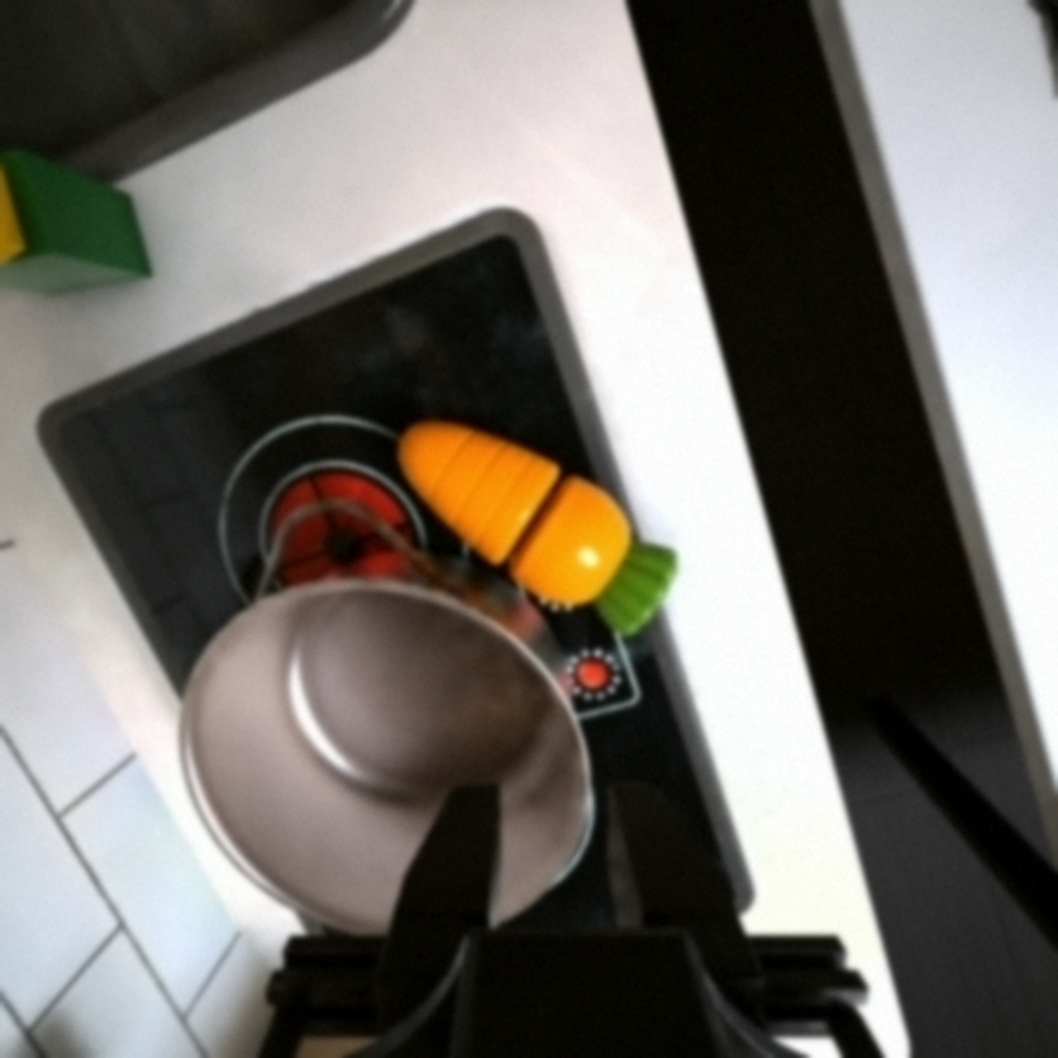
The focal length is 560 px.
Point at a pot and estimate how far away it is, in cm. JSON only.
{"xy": [318, 728], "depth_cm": 22.0}
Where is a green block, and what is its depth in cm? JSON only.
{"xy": [91, 245], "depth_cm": 16.6}
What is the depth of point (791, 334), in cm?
68.7
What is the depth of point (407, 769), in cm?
22.2
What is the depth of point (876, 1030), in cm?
24.0
